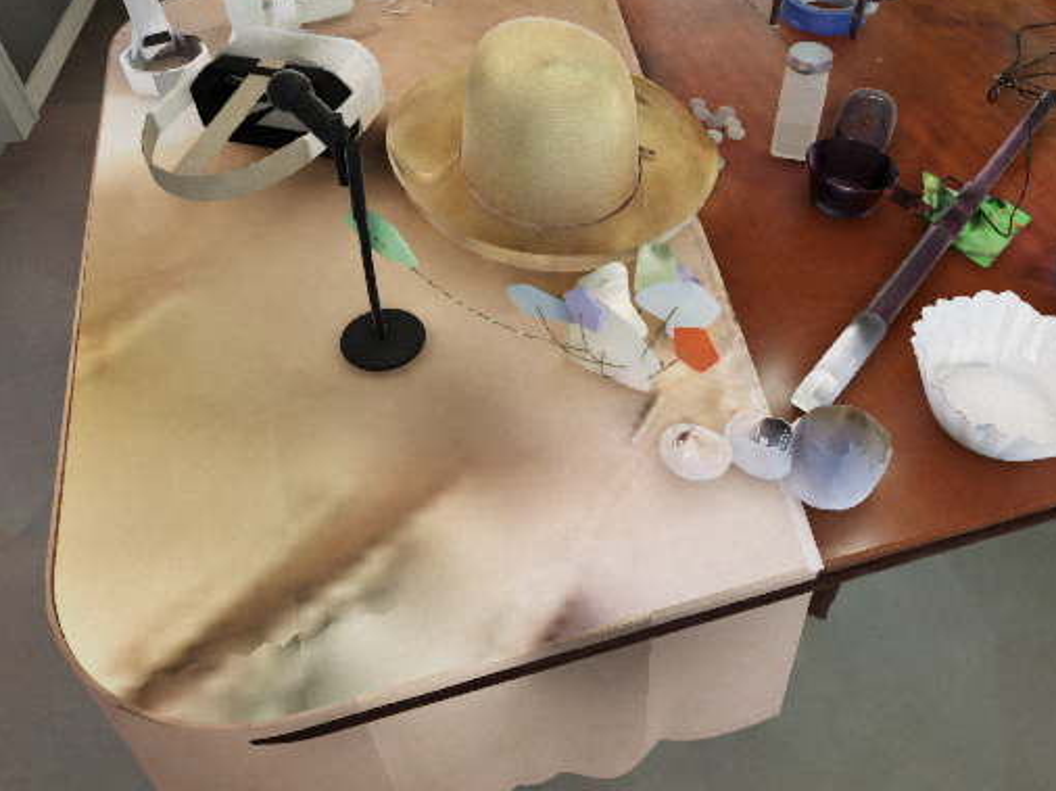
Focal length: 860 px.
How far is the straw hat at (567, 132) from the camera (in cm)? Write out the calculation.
Real size ~ 21.1 cm
Edge pixels: (471, 250), (623, 64)
Size in the image = sqrt((623 - 471)**2 + (250 - 64)**2) = 240 px
Distance = focal length * real size / size in the image = 860 * 21.1 / 240 = 75.6 cm
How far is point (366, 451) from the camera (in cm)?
63.7
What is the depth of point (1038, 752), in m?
1.269
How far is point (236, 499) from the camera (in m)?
0.607
